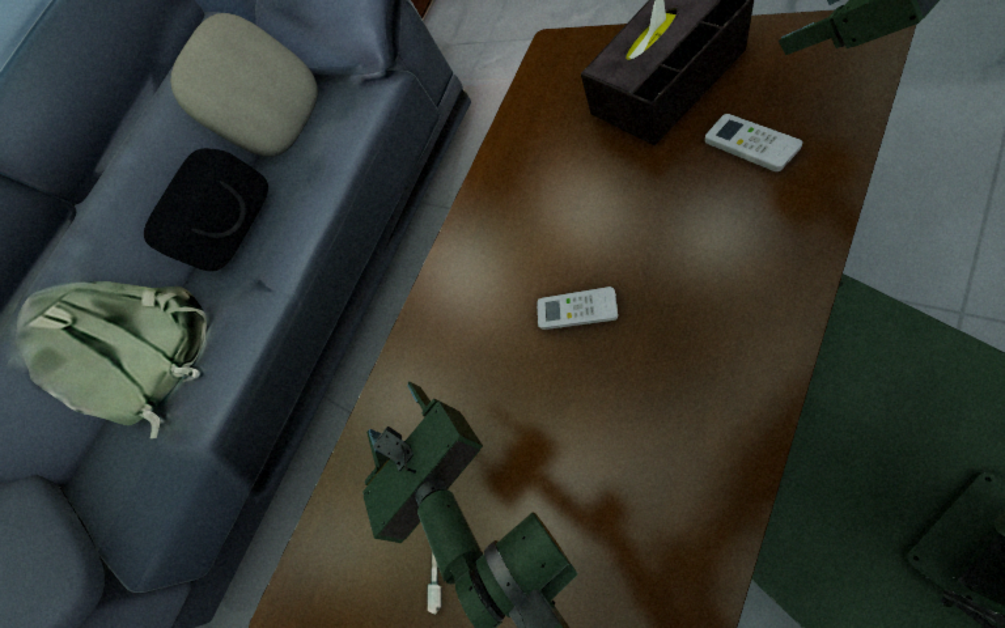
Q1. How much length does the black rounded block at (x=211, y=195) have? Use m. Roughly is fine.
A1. 0.35

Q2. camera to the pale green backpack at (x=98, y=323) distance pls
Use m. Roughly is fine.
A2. 1.10

